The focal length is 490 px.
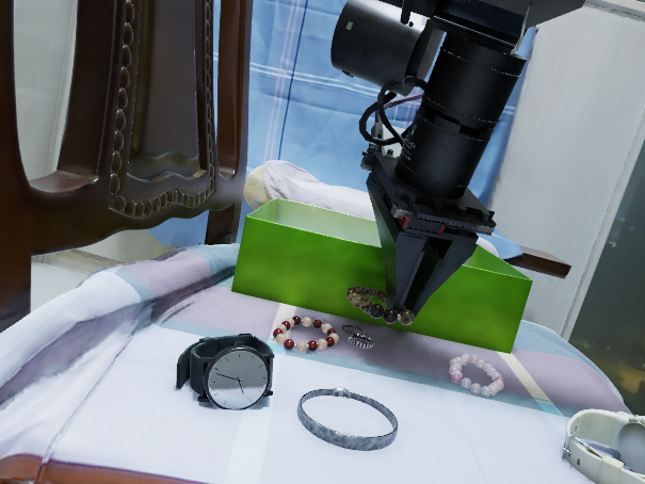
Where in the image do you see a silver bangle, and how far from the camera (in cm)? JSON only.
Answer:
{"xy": [366, 445], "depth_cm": 25.5}

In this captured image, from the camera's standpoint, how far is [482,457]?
10.79 inches

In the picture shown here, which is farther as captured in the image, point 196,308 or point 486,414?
point 196,308

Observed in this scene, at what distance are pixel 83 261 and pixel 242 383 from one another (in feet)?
4.663

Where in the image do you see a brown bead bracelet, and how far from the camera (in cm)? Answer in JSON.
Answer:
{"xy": [367, 303], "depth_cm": 38.4}

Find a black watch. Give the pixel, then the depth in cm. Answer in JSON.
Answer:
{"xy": [235, 357], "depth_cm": 26.6}

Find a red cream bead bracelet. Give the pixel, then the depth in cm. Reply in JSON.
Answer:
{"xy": [302, 348], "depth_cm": 36.0}

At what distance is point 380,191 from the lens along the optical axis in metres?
0.393

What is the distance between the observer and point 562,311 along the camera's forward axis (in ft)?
4.651

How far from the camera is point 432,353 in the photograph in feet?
1.387

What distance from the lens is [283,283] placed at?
1.515 feet

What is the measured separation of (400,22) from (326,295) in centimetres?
24.4

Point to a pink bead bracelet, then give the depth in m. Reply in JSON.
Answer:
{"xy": [476, 388], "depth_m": 0.357}

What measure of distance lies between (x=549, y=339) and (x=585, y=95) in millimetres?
1039

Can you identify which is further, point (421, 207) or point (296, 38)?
point (296, 38)

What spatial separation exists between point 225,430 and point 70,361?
96 millimetres

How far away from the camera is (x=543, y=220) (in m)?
1.377

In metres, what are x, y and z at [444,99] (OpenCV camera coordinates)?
(0.082, -0.096, 0.329)

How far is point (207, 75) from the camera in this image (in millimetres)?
462

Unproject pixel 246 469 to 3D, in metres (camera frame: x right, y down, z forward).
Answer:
(-0.034, 0.103, 0.222)

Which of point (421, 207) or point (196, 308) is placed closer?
point (421, 207)

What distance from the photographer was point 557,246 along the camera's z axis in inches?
54.60
